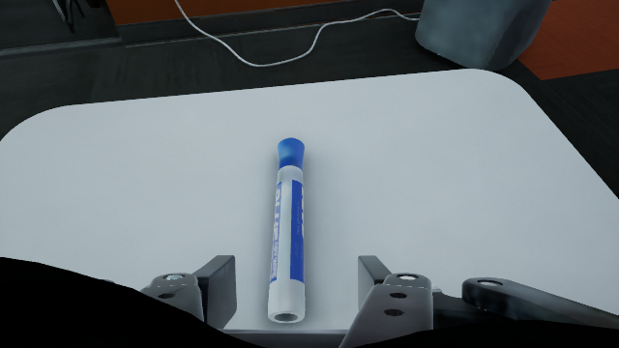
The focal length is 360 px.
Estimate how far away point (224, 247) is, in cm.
20.9
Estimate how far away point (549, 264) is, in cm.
20.3
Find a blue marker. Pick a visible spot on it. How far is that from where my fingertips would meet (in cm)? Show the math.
Where the fingertips would meet: at (297, 281), depth ≈ 14.1 cm
Blue marker: at (286, 194), depth ≈ 21.2 cm
Forward = object depth - fingertip depth = 21.2 - 14.1 = 7.1 cm
Right of the fingertips ≈ -0.9 cm
Down from the fingertips ≈ -3.0 cm
Straight-line distance = sqrt(forward^2 + right^2 + down^2) = sqrt(7.1^2 + (-0.9)^2 + (-3.0)^2) = 7.8 cm
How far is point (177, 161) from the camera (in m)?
0.252
